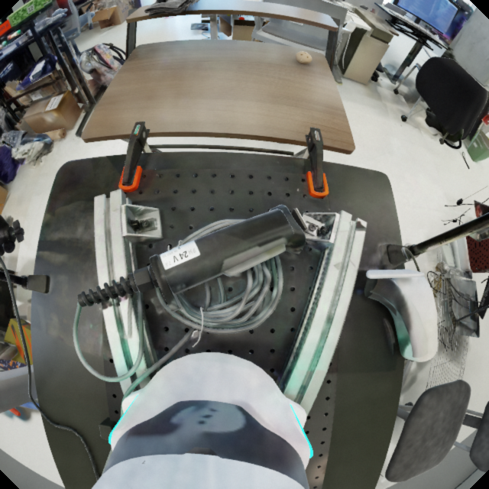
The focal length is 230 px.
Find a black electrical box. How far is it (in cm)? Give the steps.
Position in the image: (250, 244)
Endpoints: (222, 228), (239, 273)
Apparent span = √((239 - 222)² + (273 - 228)²) = 48 px
Physical span ≈ 4.8 cm
Depth = focal length × physical span / apparent span = 230 × 4.8 / 48 = 23.0 cm
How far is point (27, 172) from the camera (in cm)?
109.4
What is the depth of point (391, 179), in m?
1.294
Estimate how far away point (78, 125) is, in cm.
121.6
